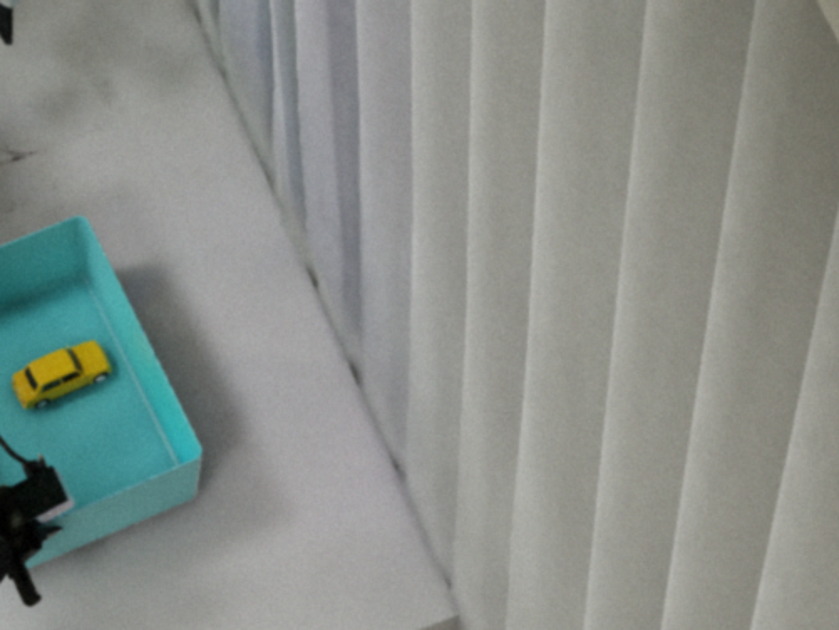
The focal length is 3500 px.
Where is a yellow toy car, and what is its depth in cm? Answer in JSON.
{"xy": [57, 377], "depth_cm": 381.8}
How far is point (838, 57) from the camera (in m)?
1.90
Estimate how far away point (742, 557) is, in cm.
248.5
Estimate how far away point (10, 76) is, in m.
4.05
